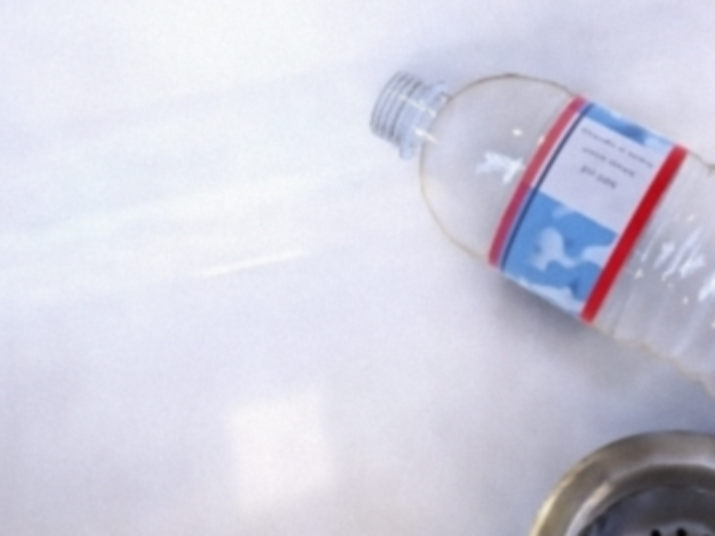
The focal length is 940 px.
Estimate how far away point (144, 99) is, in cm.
33.4
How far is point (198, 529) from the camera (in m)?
0.307
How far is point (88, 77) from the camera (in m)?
0.323
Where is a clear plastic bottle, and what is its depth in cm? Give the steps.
Location: (524, 153)
Endpoints: (601, 333), (690, 152)
Apparent size = √((690 - 601)² + (333 - 152)²) = 202 px
Physical size ≈ 6.5 cm
Depth = focal length · physical size / apparent size = 940 · 6.5 / 202 = 30.2 cm
